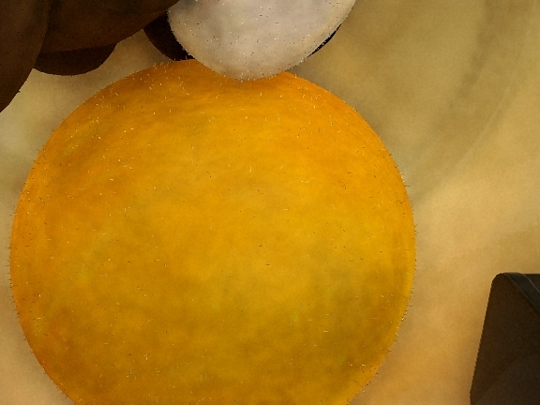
the orange round plush toy seen at column 139, row 288 distance from viewpoint ... 2.5 in
closest to lens, the point at column 399, row 194 or the point at column 425, row 8 ... the point at column 399, row 194
camera range to the point at column 443, row 11 ... 4.0 in
